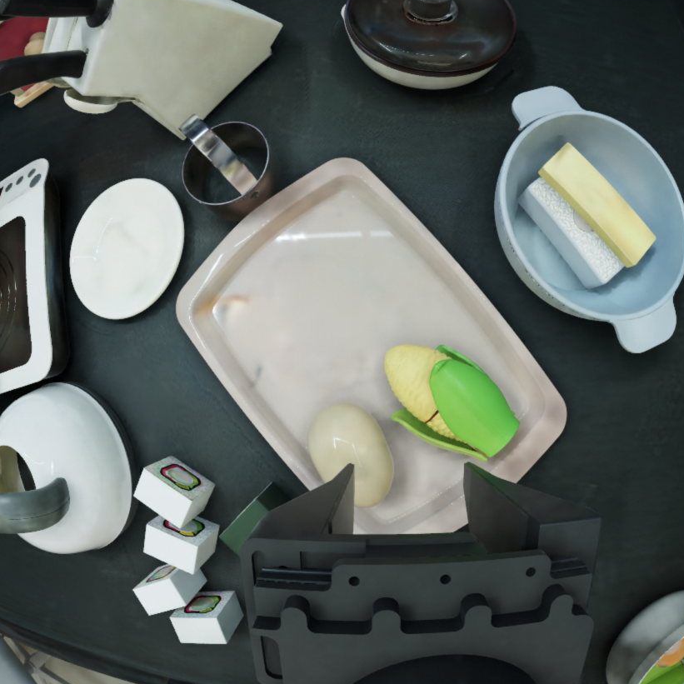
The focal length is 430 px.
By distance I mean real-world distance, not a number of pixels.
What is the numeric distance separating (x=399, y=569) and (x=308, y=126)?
0.267 metres

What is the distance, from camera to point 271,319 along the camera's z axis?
25.8 cm

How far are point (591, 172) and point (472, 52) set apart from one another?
0.102 metres

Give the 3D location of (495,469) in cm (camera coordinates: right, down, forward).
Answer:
(8.8, 7.4, 23.0)

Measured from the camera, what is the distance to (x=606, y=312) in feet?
0.677

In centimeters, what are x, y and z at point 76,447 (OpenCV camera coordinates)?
(-16.5, 6.2, 22.4)

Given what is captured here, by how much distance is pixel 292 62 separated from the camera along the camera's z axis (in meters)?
0.267

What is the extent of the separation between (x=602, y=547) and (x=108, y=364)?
0.366 m

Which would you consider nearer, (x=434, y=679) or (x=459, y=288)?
(x=434, y=679)

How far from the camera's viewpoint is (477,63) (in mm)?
214

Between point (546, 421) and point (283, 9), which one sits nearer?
point (546, 421)

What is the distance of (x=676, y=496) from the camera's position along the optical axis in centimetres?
22.3

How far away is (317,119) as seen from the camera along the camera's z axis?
0.263 m

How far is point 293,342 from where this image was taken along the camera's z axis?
0.840ft

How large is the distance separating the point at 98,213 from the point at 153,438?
167mm

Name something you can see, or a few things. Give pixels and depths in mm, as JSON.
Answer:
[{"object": "white round pot", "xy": [632, 662], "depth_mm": 184}, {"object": "dark brown pot lid", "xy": [424, 14], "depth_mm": 208}, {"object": "white kettle", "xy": [62, 463], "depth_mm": 215}]

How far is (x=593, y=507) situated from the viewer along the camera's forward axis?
0.231m

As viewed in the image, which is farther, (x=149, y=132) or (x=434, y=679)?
(x=149, y=132)
